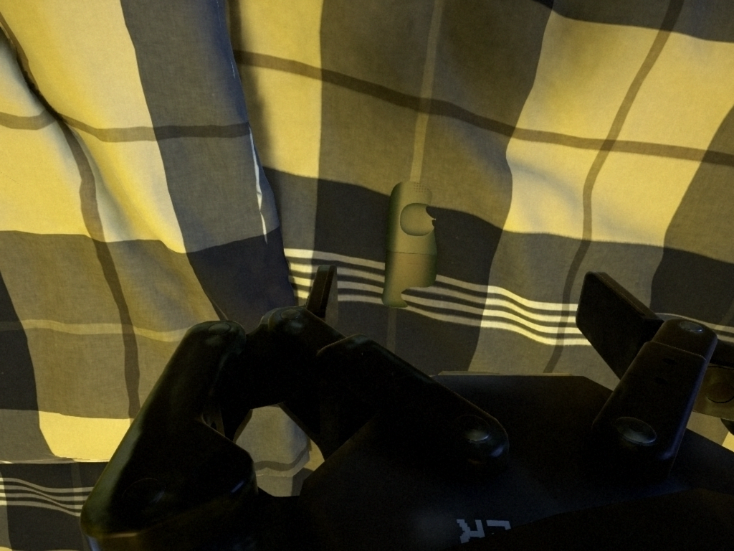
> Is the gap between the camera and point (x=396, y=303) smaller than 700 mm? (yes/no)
Yes
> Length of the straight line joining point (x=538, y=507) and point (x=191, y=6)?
293 mm
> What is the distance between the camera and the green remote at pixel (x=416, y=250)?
365 mm
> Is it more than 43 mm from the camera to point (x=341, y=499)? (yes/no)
Yes
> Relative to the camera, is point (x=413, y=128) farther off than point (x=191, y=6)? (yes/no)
Yes
